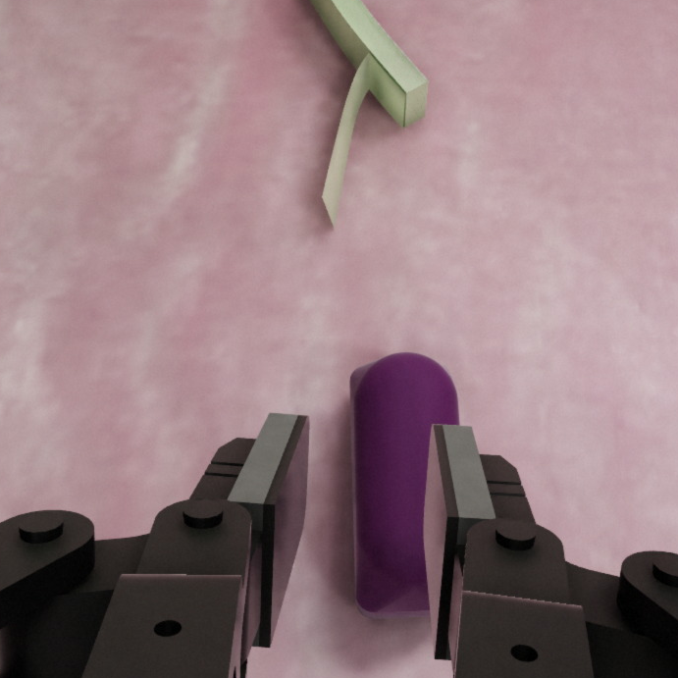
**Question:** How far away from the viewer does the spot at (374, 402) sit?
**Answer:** 207 millimetres

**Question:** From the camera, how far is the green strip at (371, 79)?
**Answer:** 286 millimetres

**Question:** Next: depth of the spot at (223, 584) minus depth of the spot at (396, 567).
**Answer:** -105 millimetres

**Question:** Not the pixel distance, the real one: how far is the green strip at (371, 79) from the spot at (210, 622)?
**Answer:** 234 millimetres

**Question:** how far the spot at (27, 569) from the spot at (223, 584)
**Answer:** 25 millimetres

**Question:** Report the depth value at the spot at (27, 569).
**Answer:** 98 millimetres

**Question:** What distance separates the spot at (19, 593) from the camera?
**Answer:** 97 millimetres

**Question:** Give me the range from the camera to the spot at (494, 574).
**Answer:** 101 millimetres

